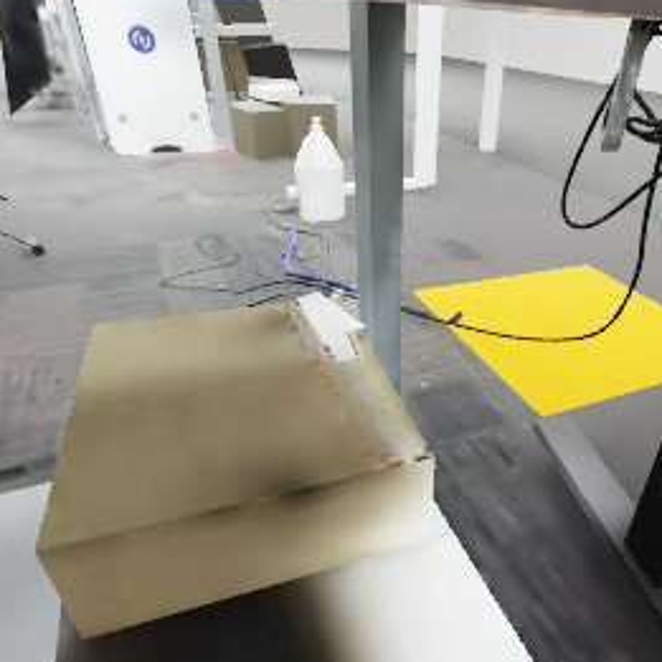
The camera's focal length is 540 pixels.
Going straight from the brown box located at (158, 523) to the spot at pixel (194, 265) covers 1.407 meters.
Measured point to point, the spot at pixel (379, 305) and the spot at pixel (138, 455) are 0.389 meters apart.
The camera's distance to the spot at pixel (138, 455) is greater than its distance to the brown box located at (158, 523) by 0.059 meters.
From where the picture was taken, the spot at pixel (495, 549) is about 0.711 meters away.
The distance from the camera to the spot at pixel (224, 577) comes out to 0.388 meters.
